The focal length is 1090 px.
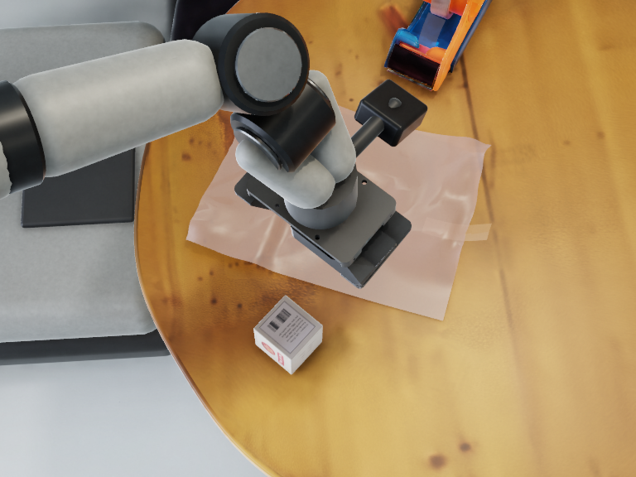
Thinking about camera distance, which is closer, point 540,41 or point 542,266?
point 542,266

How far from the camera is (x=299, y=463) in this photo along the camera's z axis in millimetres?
953

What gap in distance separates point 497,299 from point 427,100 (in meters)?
0.220

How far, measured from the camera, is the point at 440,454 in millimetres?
955

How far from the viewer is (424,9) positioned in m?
1.126

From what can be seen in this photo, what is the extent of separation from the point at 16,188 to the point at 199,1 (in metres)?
0.920

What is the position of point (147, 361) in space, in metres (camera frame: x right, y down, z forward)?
(-0.244, 0.176, 1.568)

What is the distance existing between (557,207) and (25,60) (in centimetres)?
84.5

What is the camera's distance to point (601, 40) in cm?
112.5

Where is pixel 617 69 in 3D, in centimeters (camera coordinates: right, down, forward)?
(30.4, -17.2, 111.2)

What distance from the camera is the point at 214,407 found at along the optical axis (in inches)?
38.30

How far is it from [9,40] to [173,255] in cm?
68.1

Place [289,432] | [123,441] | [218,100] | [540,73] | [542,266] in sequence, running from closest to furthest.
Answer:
[218,100] < [289,432] < [542,266] < [540,73] < [123,441]

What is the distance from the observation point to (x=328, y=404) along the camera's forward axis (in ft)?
3.194

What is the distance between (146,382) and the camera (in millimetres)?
1556

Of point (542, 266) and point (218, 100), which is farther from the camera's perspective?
point (542, 266)

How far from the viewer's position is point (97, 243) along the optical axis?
1.435m
